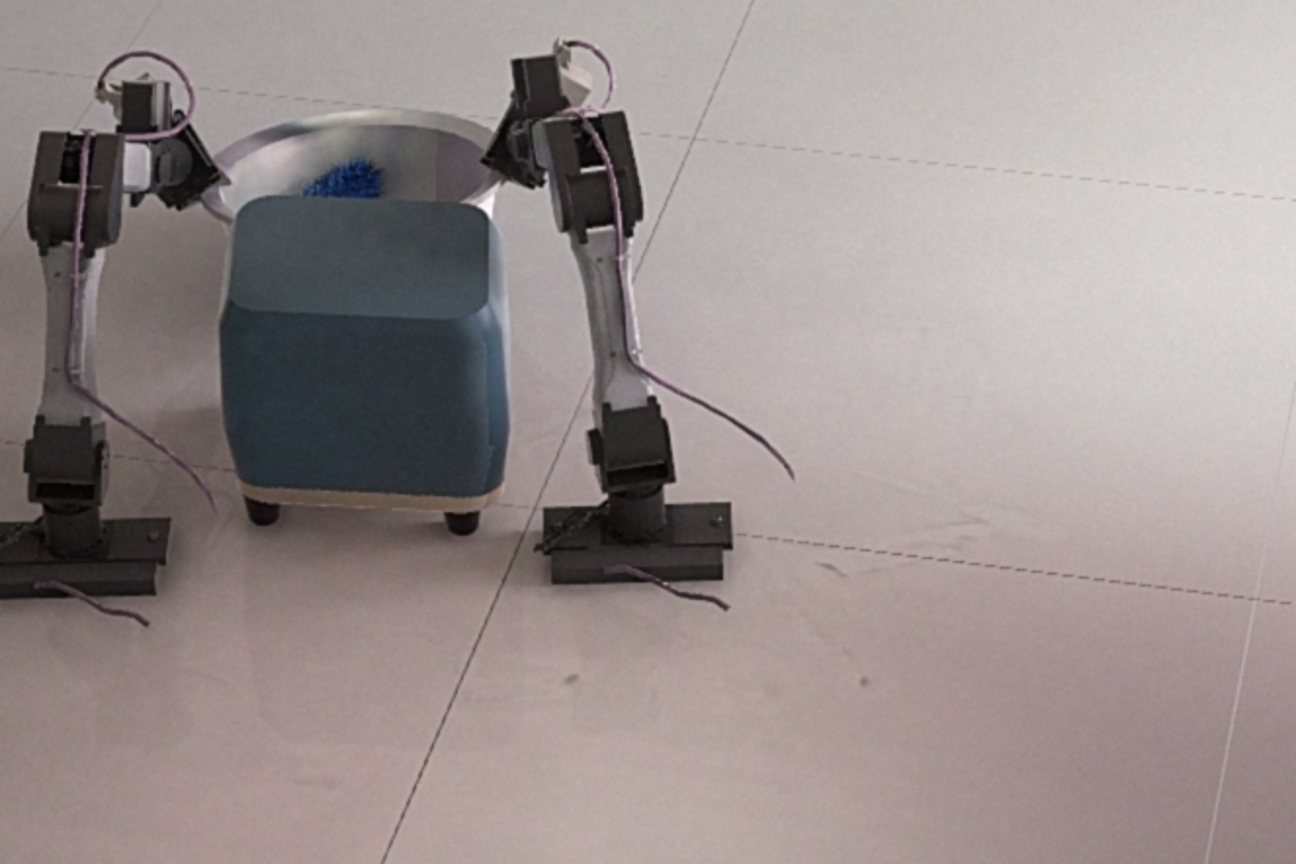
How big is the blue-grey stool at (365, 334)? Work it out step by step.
Physical size ≈ 34.4 cm
Endpoints: (358, 508), (371, 199)
Size in pixels = sqrt((371 - 358)^2 + (508 - 199)^2) = 309 px
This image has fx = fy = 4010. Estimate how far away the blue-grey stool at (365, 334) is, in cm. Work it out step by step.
Depth = focal length * physical size / size in pixels = 4010 * 34.4 / 309 = 446.4 cm
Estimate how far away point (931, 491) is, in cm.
448.2
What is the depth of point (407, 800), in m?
4.08
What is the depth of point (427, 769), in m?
4.12
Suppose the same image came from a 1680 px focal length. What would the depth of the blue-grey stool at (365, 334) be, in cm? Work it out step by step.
Depth = focal length * physical size / size in pixels = 1680 * 34.4 / 309 = 187.0 cm
